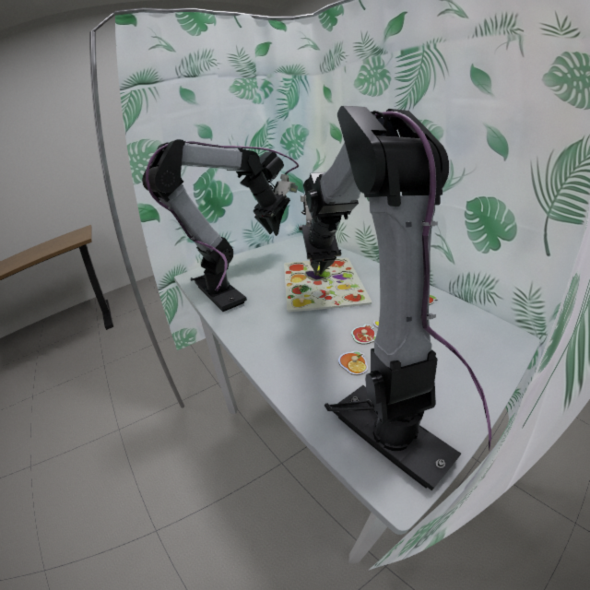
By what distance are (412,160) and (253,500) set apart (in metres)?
1.189

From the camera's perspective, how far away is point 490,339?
1.934ft

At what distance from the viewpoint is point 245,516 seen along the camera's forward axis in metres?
0.893

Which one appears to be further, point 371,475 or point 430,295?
point 430,295

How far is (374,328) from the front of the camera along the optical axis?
669mm

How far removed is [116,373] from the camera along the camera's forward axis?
1588 millimetres

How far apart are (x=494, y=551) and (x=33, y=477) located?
2050 mm

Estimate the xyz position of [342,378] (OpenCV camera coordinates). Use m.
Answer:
(0.089, 0.157, 0.542)

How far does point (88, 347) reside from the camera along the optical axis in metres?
1.821

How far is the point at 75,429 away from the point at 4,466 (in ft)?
1.835

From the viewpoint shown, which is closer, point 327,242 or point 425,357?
point 425,357

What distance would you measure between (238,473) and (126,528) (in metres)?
0.545

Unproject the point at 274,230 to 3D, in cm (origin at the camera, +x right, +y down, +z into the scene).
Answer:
(-6.4, -19.8, 90.9)

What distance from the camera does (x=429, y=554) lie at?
685mm

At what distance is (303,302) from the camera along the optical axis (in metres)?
0.772

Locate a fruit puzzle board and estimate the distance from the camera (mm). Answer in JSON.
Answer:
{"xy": [293, 275], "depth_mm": 926}

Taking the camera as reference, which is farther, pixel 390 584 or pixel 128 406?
pixel 128 406

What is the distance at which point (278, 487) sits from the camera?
1.006 metres
